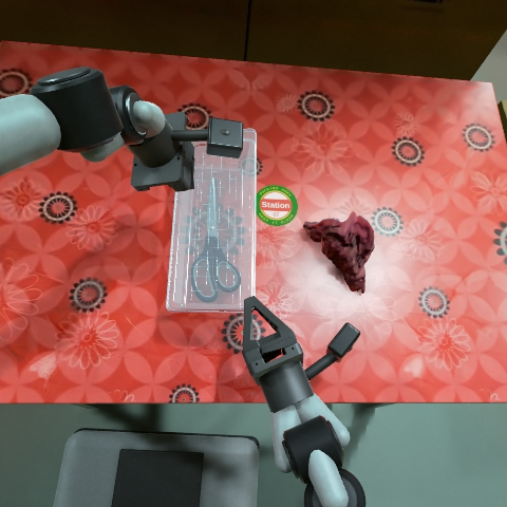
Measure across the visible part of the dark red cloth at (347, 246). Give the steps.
Actual size ≈ 8.3 cm
Opposite edges: (330, 260), (372, 228)
Apparent size = √((372 - 330)² + (260 - 228)²) = 53 px
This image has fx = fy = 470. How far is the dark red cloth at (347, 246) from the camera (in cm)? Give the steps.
Depth = focal length · actual size / apparent size = 470 · 8.3 / 53 = 73.6 cm
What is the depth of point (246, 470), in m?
1.138
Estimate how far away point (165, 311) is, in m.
0.684
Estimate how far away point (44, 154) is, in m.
0.402
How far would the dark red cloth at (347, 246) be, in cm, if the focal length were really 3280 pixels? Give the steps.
Depth = focal length · actual size / apparent size = 3280 · 8.3 / 53 = 513.7 cm
